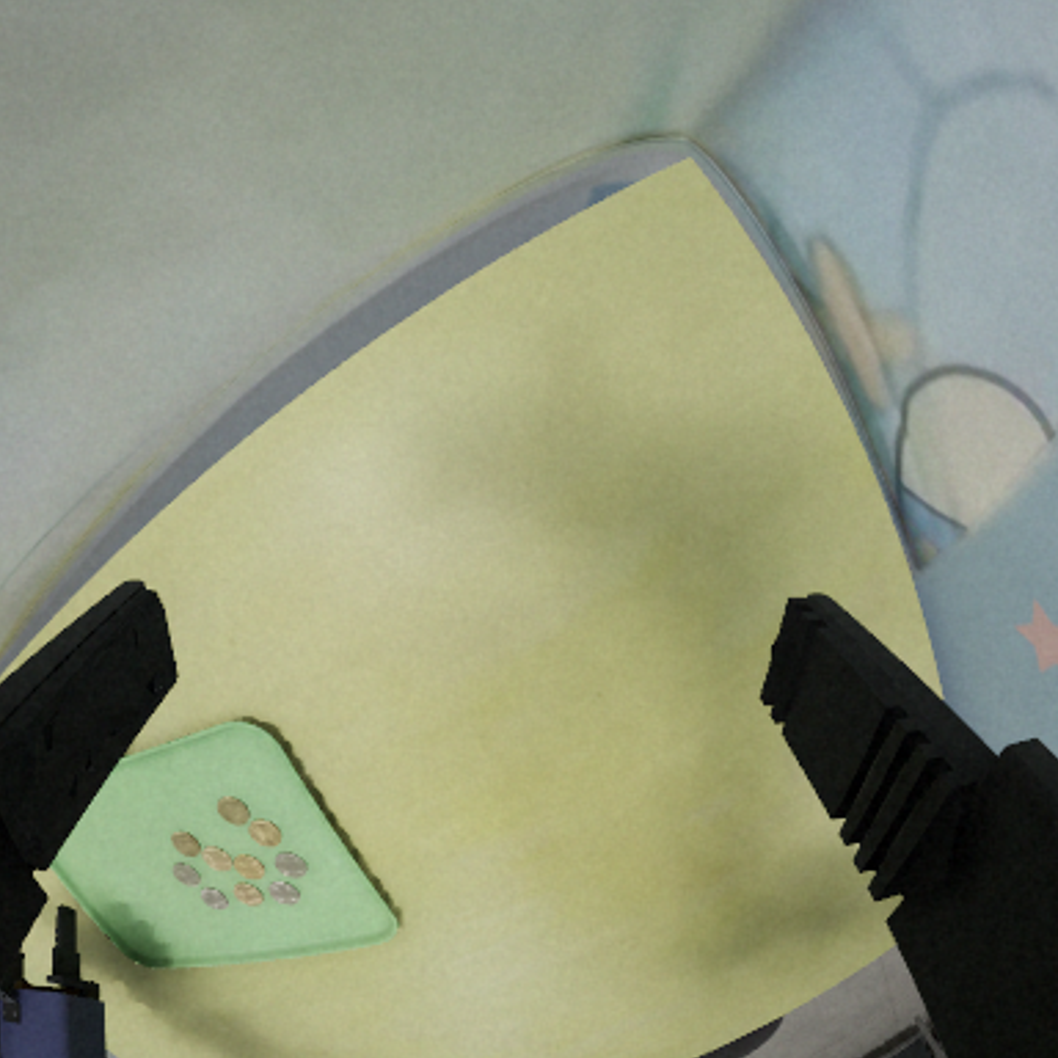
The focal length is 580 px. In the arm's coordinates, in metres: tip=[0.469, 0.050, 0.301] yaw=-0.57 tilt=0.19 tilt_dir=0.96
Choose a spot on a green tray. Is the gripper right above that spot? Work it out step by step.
Green tray: pixel (216, 761)
Going straight down, the gripper lands at: (477, 486)
Error right in the image ≈ -0.163 m
Error up in the image ≈ -0.175 m
Image right, in the arm's axes = (cos(yaw), sin(yaw)) = (cos(-0.57), sin(-0.57)) = (0.842, -0.540)
Image up, in the arm's axes = (-sin(yaw), cos(yaw)) = (0.540, 0.842)
Move = error right × image right + error up × image up = -0.163 × (0.842, -0.540) + (-0.175) × (0.540, 0.842) = (-0.232, -0.059) m
New position = tip + move = (0.469, 0.050) + (-0.232, -0.059) = (0.237, -0.009) m
Length of the move = √((-0.232)² + (-0.059)²) = 0.239 m
Lined up (within 0.02 m)? 0.239 ≥ 0.02, so no
